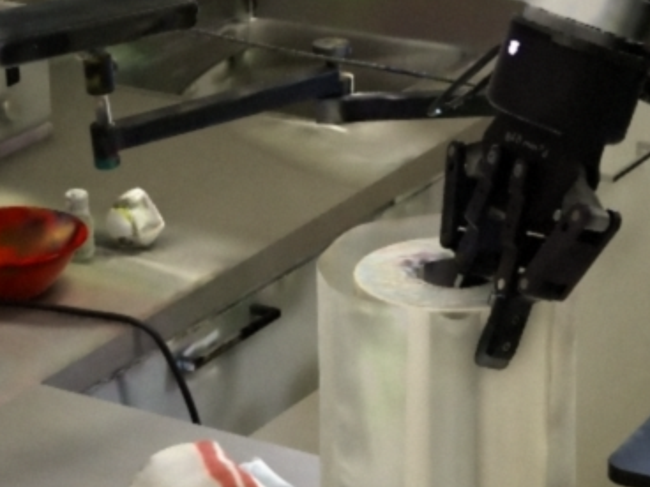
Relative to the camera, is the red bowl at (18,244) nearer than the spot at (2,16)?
No

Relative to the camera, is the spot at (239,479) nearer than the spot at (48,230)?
Yes

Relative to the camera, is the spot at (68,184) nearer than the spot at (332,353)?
No

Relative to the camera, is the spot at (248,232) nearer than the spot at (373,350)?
No

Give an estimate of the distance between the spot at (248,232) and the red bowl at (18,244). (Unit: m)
0.26 meters

